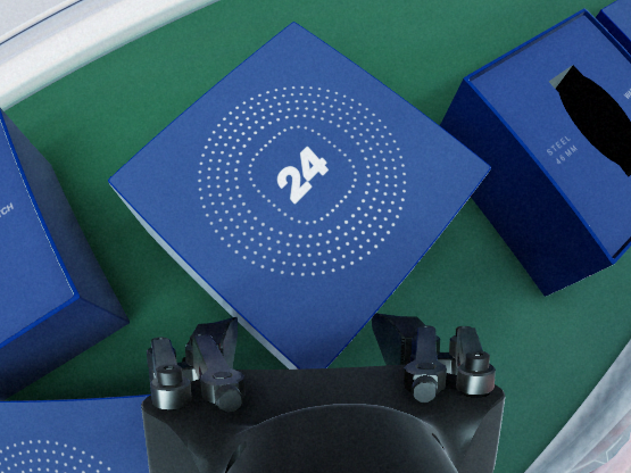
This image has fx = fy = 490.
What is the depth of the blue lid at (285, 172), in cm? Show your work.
True size ≈ 12.4 cm
Opposite edges: (200, 96), (403, 279)
Size in pixels = √((403 − 200)² + (279 − 96)²) = 273 px
Distance = focal length × true size / size in pixels = 490 × 12.4 / 273 = 22.3 cm
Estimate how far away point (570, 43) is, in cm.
25.5
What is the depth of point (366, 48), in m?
0.34
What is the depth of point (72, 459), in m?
0.17
